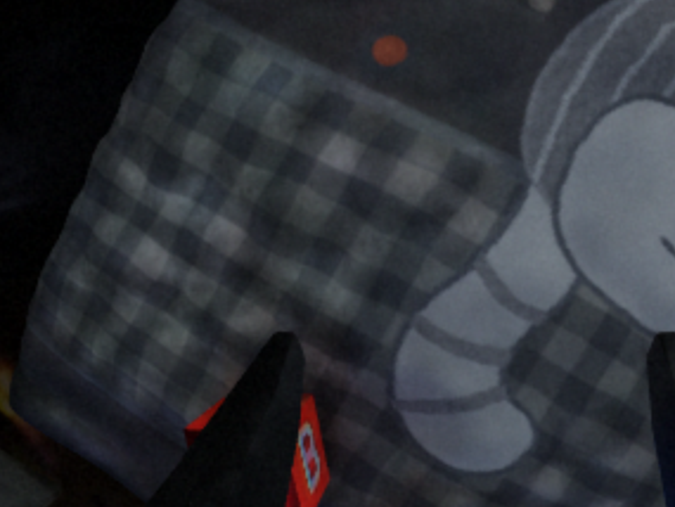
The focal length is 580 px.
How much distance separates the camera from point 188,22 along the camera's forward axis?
0.17 metres

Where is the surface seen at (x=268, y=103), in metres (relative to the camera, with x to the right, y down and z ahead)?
(-0.021, -0.044, 0.167)

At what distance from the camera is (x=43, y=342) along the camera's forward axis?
19.8 cm

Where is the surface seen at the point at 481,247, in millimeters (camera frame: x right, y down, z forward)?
(40, -1, 157)

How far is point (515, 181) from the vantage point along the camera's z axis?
0.510 feet

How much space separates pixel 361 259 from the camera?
0.542 feet

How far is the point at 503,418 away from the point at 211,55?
14.1 centimetres

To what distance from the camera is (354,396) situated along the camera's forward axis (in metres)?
0.17

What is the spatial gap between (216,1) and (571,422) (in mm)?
170

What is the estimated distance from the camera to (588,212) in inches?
5.93

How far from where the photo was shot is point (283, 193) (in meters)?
0.17

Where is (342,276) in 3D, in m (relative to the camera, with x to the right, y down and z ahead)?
(0.001, 0.006, 0.166)

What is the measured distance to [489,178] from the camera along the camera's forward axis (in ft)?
0.51

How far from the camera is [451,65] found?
0.511 feet

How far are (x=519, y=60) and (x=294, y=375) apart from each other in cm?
10.6
